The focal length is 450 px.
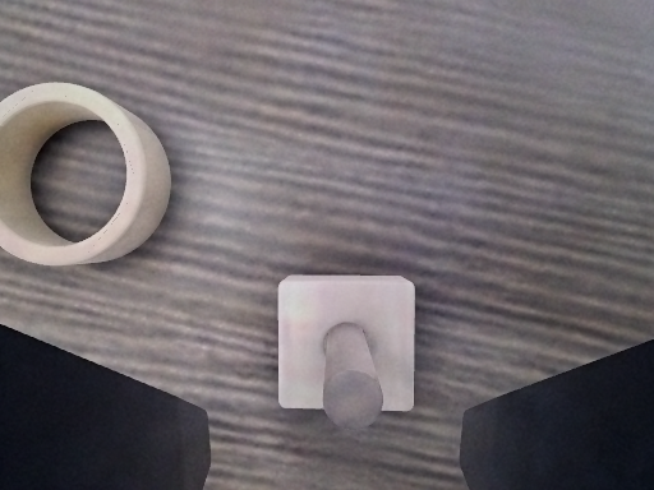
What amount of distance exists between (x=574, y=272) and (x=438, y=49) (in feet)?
0.215

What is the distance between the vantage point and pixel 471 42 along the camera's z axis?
0.112 meters

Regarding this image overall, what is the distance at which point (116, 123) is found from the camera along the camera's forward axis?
97 mm

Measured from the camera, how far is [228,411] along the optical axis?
0.114 meters

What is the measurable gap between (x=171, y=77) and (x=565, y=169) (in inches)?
4.00

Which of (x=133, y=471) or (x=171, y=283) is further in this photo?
(x=171, y=283)

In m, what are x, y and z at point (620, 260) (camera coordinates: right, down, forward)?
(0.073, 0.004, 0.111)

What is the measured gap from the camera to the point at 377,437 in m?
0.113

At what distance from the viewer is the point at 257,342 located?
0.113 metres

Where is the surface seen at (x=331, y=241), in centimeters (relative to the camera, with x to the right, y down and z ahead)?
(0.1, -0.1, 11.3)

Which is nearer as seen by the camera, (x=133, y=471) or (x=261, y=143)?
(x=133, y=471)

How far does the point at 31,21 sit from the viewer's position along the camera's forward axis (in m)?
0.114

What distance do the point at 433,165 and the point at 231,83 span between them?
0.180 feet

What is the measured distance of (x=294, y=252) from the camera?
11.3cm

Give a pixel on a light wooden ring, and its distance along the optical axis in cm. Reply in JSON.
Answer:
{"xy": [18, 222], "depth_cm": 10.4}

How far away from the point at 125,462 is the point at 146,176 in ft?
0.211

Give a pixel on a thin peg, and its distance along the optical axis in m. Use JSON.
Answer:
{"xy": [359, 403], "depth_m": 0.063}

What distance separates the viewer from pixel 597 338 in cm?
11.2
